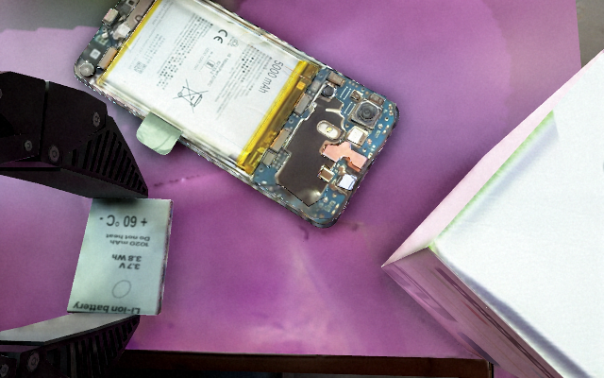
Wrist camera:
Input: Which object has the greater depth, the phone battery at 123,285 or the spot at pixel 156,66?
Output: spot at pixel 156,66
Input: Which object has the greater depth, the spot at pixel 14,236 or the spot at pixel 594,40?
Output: spot at pixel 594,40
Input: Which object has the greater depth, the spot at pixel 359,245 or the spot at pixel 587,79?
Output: spot at pixel 359,245
